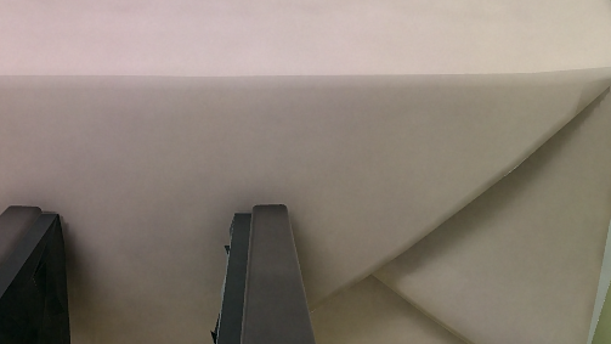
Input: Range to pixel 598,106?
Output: approx. 104 millimeters
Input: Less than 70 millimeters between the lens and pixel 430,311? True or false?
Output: false
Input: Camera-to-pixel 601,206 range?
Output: approx. 113 millimeters
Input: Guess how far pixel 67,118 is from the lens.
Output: approx. 101 millimeters
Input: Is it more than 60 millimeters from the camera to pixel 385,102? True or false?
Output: true
